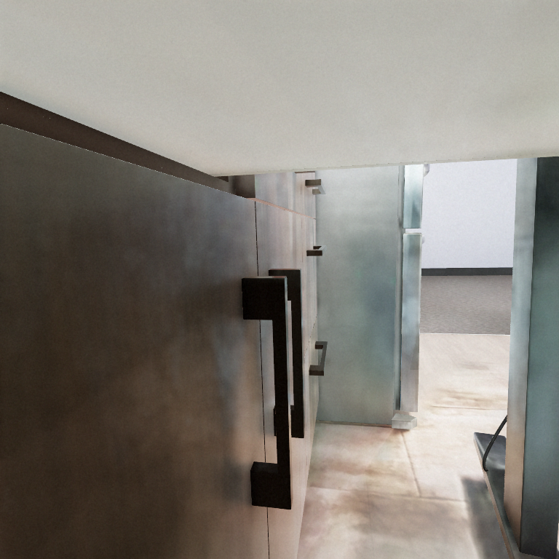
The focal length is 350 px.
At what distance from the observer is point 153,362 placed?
5.93 inches

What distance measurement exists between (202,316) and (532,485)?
636 millimetres

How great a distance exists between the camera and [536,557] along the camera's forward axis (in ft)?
1.85

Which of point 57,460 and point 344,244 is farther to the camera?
point 344,244

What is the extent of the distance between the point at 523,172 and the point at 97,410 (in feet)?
2.14

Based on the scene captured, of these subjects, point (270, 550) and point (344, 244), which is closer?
point (270, 550)

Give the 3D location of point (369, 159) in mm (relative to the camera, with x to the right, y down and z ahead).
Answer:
(61, -82, 241)

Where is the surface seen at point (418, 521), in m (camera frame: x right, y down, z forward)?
(0.307, 0.532, 0.779)

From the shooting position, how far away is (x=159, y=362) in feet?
0.51

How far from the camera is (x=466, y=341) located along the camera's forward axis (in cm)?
197.0

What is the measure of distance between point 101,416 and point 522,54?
167 mm

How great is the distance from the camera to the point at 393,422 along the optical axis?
113.7 cm

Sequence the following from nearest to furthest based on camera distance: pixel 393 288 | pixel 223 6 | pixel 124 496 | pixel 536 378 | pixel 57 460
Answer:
pixel 223 6 < pixel 57 460 < pixel 124 496 < pixel 536 378 < pixel 393 288

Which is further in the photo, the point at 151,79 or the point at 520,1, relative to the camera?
the point at 151,79

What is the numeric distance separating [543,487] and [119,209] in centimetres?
71.6

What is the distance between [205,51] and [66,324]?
0.277 feet

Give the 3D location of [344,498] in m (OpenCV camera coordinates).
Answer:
(0.156, 0.527, 0.850)

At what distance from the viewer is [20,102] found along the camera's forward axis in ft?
0.37

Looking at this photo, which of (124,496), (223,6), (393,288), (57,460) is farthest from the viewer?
(393,288)

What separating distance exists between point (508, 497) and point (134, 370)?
30.43 inches

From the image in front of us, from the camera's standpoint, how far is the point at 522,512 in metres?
0.56

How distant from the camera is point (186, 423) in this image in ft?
0.60

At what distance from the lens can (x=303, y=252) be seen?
28.64 inches
